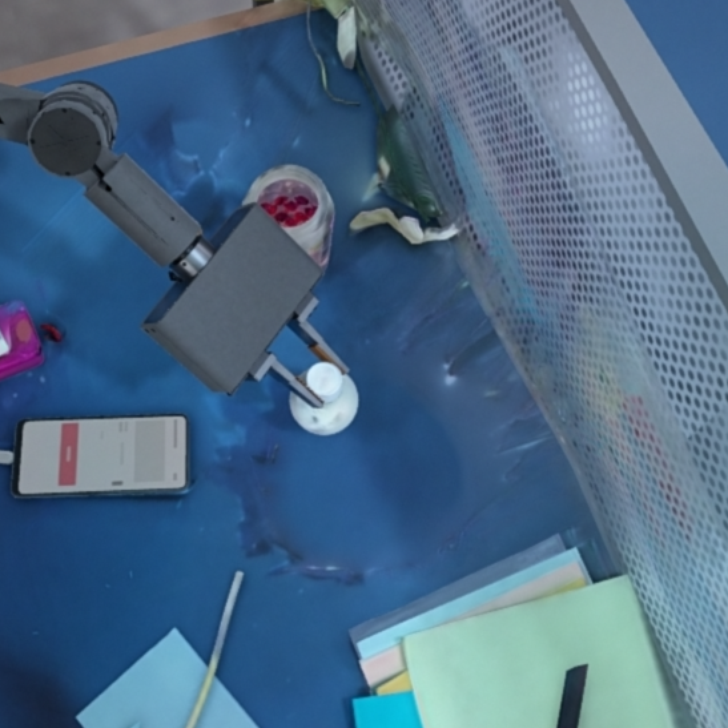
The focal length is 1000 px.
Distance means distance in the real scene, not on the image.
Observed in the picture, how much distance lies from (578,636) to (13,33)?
171.9 cm

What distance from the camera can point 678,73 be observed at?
114.4 centimetres

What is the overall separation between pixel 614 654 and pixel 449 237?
1.385 feet

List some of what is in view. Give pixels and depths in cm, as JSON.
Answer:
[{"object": "green paper sheet", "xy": [506, 680], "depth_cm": 87.3}, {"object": "phone", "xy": [111, 462], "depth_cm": 92.1}, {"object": "light blue paper square", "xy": [148, 686], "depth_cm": 85.9}, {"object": "magenta block", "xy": [15, 322], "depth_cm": 93.6}]

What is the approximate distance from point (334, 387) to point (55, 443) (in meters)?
0.275

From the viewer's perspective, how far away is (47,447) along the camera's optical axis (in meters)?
0.922

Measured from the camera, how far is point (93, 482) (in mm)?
913

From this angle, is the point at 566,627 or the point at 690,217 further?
the point at 566,627

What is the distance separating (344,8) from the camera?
44.53 inches

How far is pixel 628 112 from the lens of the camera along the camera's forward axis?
0.660 metres

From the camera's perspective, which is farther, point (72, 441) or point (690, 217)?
point (72, 441)

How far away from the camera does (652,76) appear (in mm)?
666

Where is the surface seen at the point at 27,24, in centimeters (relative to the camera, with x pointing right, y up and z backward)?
(-70.4, 70.9, -202.8)

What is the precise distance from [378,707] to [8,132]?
0.561m

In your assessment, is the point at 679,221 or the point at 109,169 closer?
the point at 679,221

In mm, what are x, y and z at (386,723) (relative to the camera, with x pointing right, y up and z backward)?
(18, -300, -856)

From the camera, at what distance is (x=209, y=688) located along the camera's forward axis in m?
0.862

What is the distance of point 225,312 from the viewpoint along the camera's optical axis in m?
0.797
